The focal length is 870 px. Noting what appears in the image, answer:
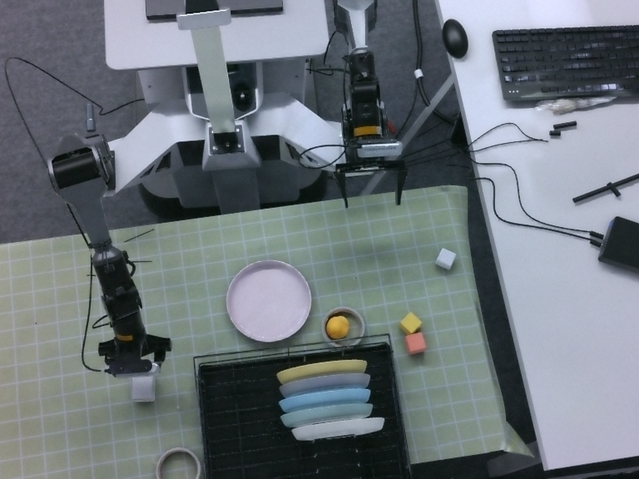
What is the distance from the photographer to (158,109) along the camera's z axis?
2.10 meters

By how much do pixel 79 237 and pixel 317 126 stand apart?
23.82 inches

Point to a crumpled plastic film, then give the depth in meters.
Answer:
[582,102], 2.059 meters

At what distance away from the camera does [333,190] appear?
2770 mm

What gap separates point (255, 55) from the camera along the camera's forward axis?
79.49 inches

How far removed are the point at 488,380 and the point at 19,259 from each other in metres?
1.06

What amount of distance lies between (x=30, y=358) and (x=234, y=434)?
469mm

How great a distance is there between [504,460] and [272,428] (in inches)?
31.16

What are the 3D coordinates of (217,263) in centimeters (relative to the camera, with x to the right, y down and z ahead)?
(-22.7, 5.3, 193.0)

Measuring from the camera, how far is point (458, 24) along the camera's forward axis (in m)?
2.10

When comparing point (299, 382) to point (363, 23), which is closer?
point (299, 382)

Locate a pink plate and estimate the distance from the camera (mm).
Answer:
(265, 313), 1887 mm

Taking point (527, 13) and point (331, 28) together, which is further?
point (331, 28)

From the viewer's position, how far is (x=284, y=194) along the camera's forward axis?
2.48m

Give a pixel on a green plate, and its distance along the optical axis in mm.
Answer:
[289,421], 1671 mm

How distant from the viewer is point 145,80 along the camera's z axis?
2.14 meters

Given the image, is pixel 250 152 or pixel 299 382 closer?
pixel 299 382

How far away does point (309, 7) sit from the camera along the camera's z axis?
2067 mm

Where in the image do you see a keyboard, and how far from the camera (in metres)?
[549,74], 2.072 metres

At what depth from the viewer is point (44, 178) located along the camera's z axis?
276.5 cm

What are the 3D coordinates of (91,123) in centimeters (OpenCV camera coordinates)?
(-52.5, -26.7, 199.0)
